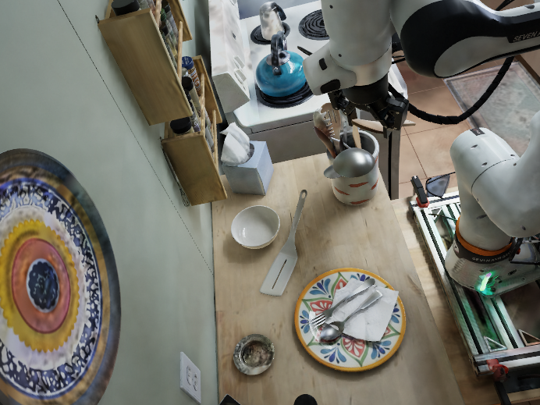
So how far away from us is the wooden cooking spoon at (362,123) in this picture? 0.813 m
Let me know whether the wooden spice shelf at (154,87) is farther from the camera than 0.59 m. Yes
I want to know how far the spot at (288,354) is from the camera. 1.081 m
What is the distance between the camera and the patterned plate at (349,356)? 1.039 m
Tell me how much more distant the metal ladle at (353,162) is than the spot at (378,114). 0.272 m
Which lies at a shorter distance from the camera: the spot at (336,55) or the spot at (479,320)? The spot at (336,55)
